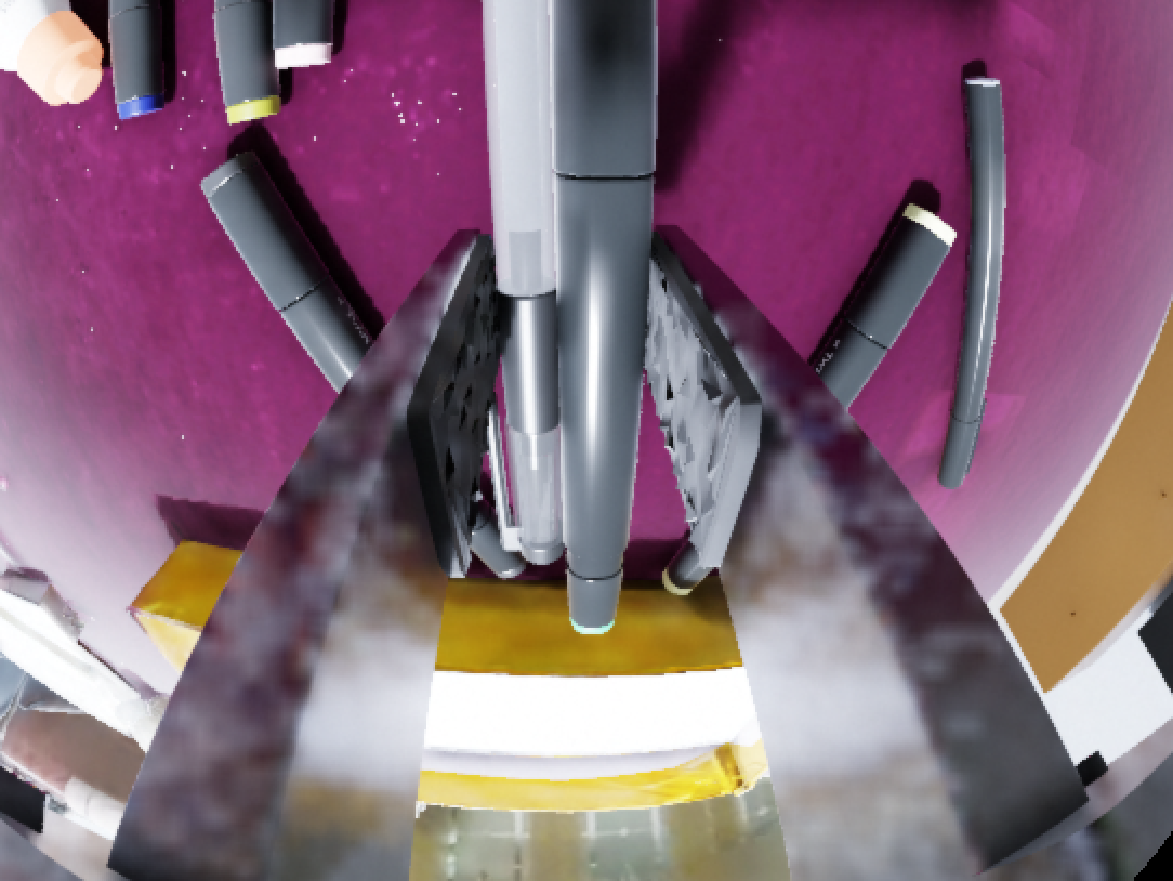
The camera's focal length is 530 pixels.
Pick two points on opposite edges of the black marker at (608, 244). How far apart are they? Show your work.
True size ~ 1.4 cm
Opposite edges: (556, 244), (650, 244)
Size in the image = 650 - 556 = 94 px
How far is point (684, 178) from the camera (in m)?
0.12
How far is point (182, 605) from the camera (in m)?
0.15
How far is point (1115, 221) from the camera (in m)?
0.11
